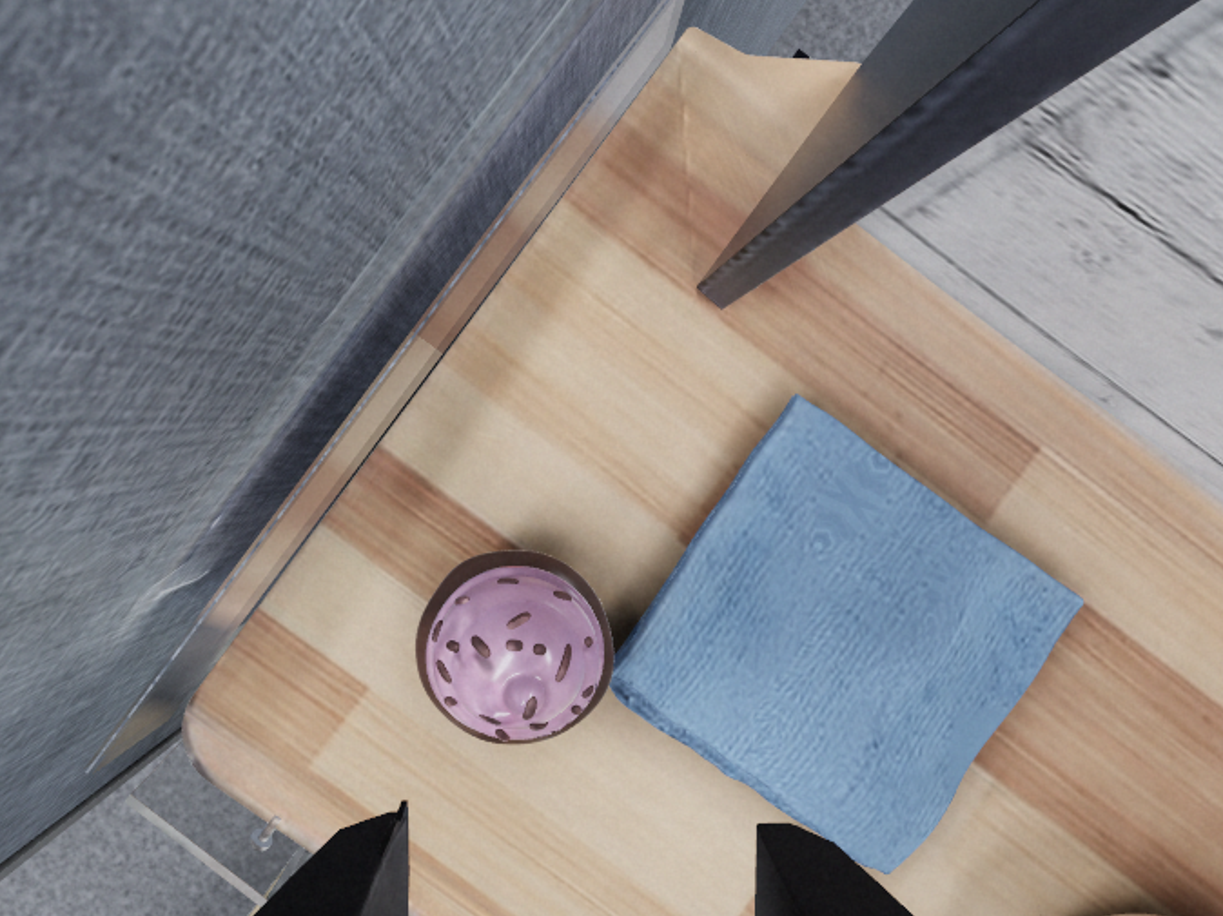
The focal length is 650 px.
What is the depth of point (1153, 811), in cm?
20.3
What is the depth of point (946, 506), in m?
0.191
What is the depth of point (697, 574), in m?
0.188
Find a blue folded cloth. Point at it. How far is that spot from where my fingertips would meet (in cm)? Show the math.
Where the fingertips would meet: pixel (585, 881), depth ≈ 10.3 cm
Blue folded cloth: pixel (931, 621), depth ≈ 19.1 cm
Ahead = object depth - fingertip depth = 19.1 - 10.3 = 8.8 cm
Right of the fingertips ≈ 10.4 cm
Down from the fingertips ≈ -1.9 cm
Total distance = √(ahead² + right² + down²) = √(8.8² + 10.4² + (-1.9)²) = 13.8 cm
